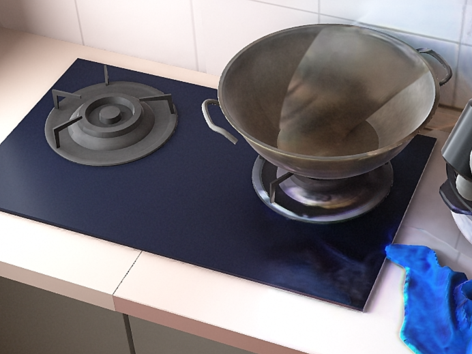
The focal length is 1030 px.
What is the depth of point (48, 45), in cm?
205.4
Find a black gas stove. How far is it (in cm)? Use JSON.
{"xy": [161, 200], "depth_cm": 170.8}
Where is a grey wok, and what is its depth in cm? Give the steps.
Location: (350, 71)
Opposite edges: (240, 50), (413, 137)
Apparent size = √((413 - 240)² + (137 - 50)²) = 194 px
Physical size ≈ 32.1 cm
Distance = focal length · physical size / apparent size = 1030 · 32.1 / 194 = 170.4 cm
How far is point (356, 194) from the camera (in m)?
1.707
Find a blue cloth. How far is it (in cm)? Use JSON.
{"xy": [471, 322], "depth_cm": 150.0}
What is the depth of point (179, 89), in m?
1.925
